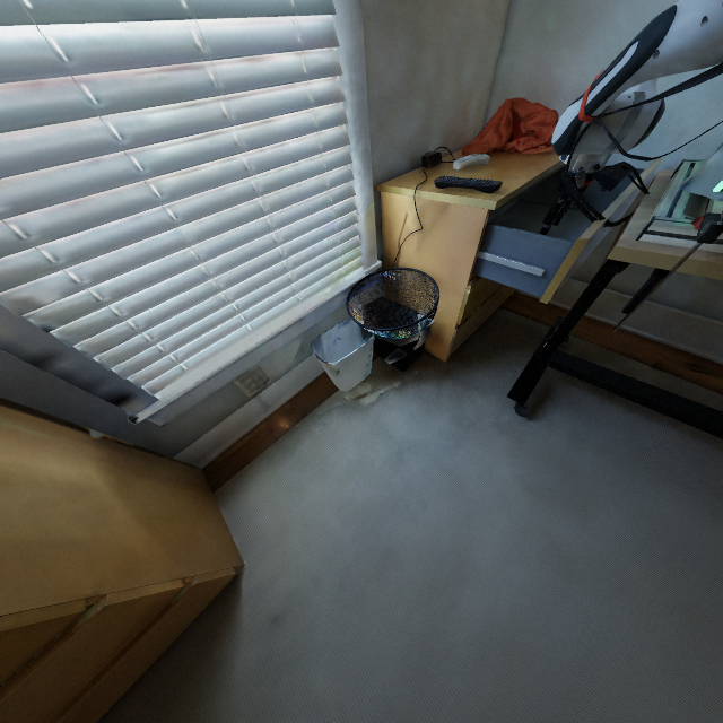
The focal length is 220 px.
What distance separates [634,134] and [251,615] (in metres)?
1.621

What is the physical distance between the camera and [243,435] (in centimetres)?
110.7

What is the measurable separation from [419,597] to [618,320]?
1.671 meters

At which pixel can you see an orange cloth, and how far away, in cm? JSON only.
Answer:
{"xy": [531, 119], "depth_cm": 89.6}

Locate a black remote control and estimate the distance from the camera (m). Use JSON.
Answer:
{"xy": [444, 181], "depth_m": 0.739}

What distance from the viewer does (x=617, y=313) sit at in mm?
1233

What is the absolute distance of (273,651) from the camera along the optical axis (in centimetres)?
66.0

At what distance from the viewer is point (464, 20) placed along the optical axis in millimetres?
831

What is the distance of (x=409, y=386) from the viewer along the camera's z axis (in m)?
1.168

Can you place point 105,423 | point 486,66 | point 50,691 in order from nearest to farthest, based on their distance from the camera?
point 50,691
point 105,423
point 486,66

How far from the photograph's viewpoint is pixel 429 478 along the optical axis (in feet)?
2.934

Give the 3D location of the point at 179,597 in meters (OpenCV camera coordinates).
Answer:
(-0.465, 0.600, 0.570)

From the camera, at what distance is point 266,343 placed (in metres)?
0.880

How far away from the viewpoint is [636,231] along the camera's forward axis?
524 millimetres

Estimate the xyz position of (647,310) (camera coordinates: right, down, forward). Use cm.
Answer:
(145.8, -26.2, 113.9)

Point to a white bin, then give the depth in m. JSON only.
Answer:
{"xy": [330, 349], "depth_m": 1.140}

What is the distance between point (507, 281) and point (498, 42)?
116.0 cm

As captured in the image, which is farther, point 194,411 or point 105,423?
point 194,411

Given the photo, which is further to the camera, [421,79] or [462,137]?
[462,137]

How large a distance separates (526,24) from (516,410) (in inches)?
63.90
